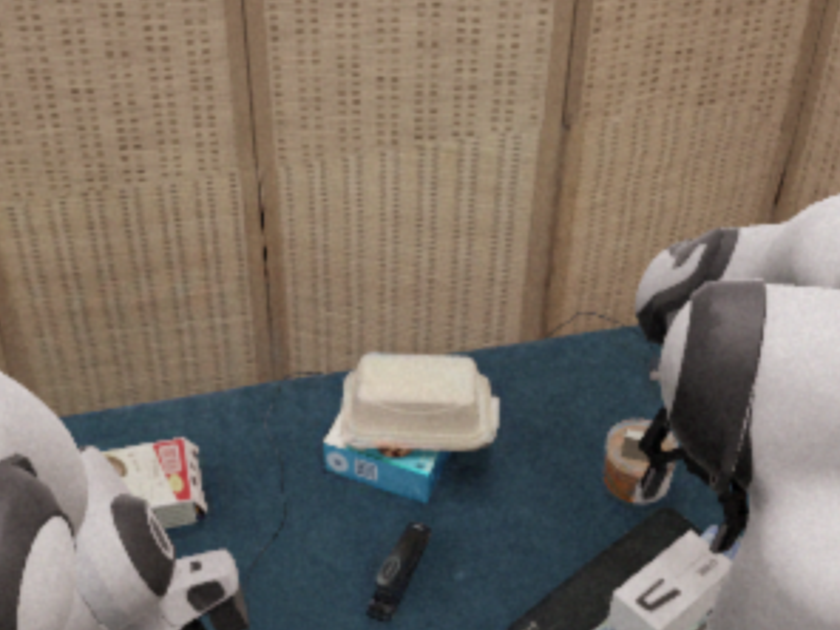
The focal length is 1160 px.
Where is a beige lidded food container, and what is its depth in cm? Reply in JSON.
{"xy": [432, 384], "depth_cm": 141.3}
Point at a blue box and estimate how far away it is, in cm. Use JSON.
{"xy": [421, 472], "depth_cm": 139.2}
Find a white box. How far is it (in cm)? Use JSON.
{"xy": [639, 603], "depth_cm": 119.0}
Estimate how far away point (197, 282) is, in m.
2.083
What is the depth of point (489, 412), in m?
1.433
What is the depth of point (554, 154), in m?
1.924
